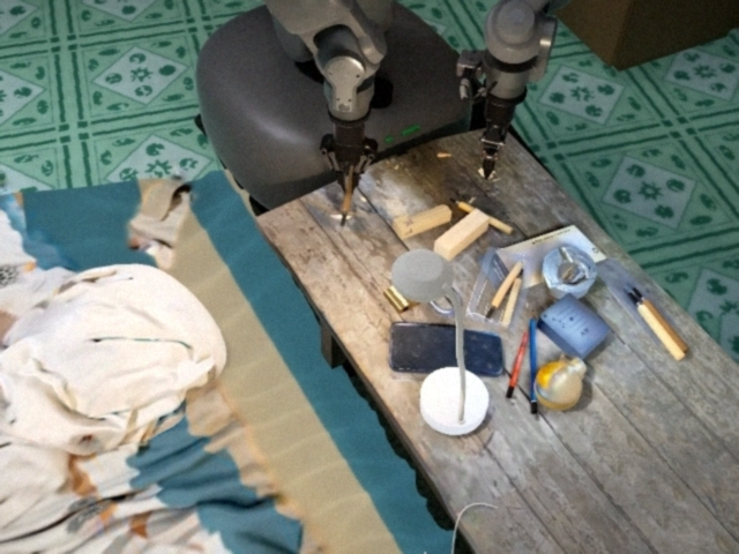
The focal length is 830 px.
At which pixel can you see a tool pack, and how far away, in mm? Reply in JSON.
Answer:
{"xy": [634, 296], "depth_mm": 1357}

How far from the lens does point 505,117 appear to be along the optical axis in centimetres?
134.1

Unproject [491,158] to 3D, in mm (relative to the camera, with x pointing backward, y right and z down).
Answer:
(-1401, 207, -201)

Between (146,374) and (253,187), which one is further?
(253,187)

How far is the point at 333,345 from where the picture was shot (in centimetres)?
152.8

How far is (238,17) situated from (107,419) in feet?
3.022

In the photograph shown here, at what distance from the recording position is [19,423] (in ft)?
4.720

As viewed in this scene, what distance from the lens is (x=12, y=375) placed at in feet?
4.865

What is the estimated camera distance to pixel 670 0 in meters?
2.055

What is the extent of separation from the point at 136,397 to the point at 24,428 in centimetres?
19.4

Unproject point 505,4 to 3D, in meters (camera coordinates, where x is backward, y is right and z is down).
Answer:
(-1.200, 0.197, -0.397)

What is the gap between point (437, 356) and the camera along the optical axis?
127.3 cm

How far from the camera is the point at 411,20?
1.837 meters

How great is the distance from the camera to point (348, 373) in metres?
1.584

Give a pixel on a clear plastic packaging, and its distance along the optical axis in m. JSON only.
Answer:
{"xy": [492, 272], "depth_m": 1.383}

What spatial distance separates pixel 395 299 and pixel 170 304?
0.480m

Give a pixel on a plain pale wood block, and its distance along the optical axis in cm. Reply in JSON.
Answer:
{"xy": [449, 246], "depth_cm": 138.3}

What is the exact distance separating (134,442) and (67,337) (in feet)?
0.768

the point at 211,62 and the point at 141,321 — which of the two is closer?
the point at 141,321

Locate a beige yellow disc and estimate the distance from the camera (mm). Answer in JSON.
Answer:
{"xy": [566, 376], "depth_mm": 1236}

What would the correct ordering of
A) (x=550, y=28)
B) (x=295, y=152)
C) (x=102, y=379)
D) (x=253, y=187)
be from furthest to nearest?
1. (x=253, y=187)
2. (x=295, y=152)
3. (x=102, y=379)
4. (x=550, y=28)

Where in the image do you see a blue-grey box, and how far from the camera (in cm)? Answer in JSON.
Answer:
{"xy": [574, 328], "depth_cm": 129.1}
